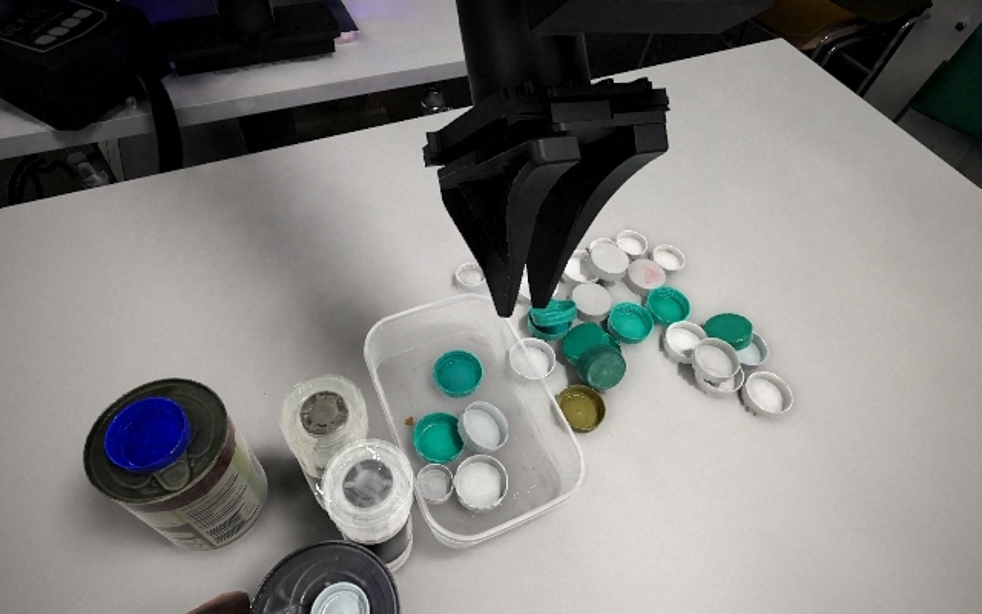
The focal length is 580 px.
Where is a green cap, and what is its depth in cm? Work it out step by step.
Position in the image: (568, 313)
Edge pixels: (532, 316), (576, 309)
Size in the image = √((576 − 532)² + (316 − 309)²) = 45 px
Physical size ≈ 3.8 cm
Distance from the camera = focal length × physical size / size in the image = 580 × 3.8 / 45 = 49.0 cm
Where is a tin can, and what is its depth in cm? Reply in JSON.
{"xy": [187, 511], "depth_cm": 33.3}
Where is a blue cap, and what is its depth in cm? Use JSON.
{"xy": [137, 447], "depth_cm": 32.3}
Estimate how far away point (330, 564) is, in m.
0.303
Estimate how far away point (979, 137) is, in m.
1.166
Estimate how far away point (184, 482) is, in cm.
31.5
